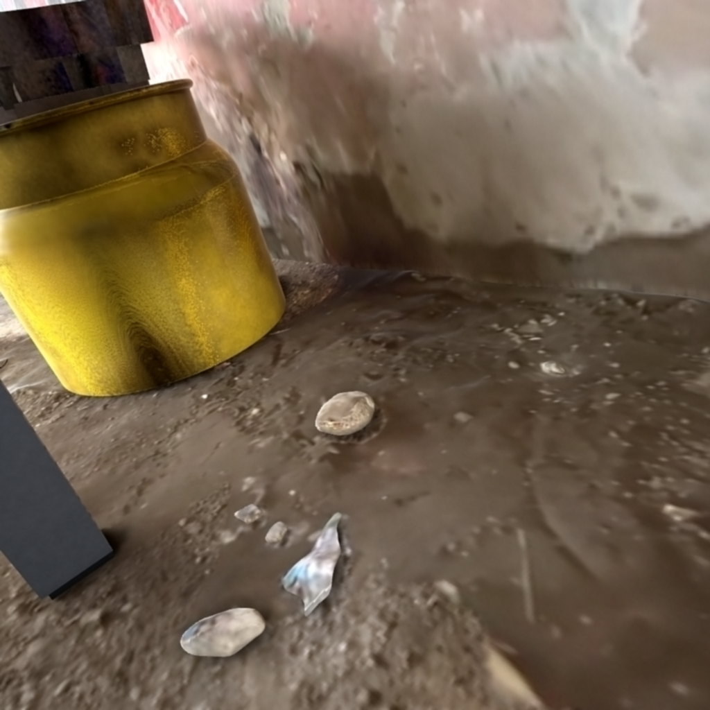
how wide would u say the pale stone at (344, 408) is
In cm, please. Approximately 4.2 centimeters.
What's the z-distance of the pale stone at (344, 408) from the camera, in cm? Approximately 35.8 centimeters.
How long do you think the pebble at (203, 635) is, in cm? Approximately 3.9 centimeters.
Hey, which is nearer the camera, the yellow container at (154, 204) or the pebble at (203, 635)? The pebble.
